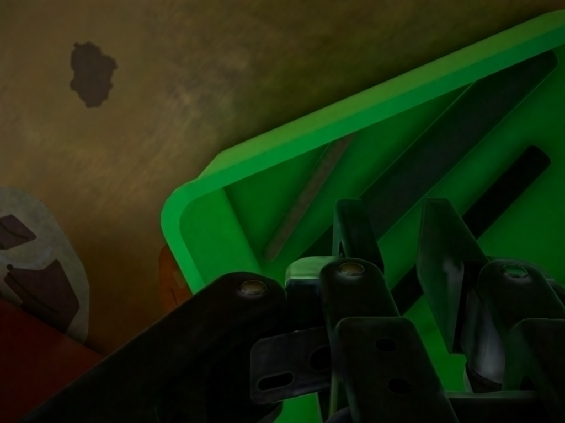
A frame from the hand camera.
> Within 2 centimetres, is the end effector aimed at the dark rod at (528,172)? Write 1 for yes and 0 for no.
0
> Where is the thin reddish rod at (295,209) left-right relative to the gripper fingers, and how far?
Left 2.1 centimetres
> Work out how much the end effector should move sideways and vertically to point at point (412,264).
Right 2.2 centimetres, down 4.3 centimetres
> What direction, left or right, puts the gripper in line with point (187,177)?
Left
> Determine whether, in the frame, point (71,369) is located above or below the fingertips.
Below
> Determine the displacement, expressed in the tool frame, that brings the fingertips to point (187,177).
Left 6.0 centimetres, down 1.3 centimetres, forward 7.6 centimetres
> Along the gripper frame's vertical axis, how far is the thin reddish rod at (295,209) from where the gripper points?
Down 2.1 centimetres
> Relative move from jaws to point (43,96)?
Left 11.0 centimetres, up 1.6 centimetres, forward 8.1 centimetres
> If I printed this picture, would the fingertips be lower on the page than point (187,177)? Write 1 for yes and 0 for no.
1
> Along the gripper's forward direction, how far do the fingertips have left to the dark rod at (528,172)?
Approx. 6.0 centimetres
